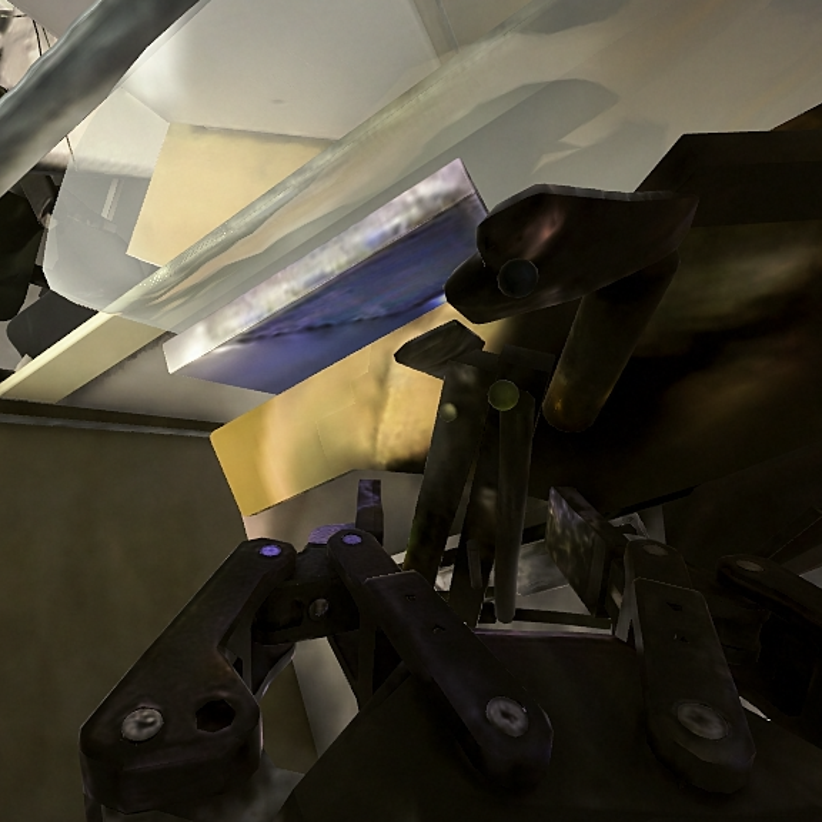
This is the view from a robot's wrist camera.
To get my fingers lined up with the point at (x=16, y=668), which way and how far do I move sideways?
17.0cm left.
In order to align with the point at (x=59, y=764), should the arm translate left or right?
Left.
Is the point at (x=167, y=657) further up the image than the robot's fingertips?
No.
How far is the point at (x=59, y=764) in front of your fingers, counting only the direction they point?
0.5cm.
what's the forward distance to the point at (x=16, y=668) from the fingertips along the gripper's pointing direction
1.5cm.
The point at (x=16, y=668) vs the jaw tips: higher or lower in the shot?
Lower.
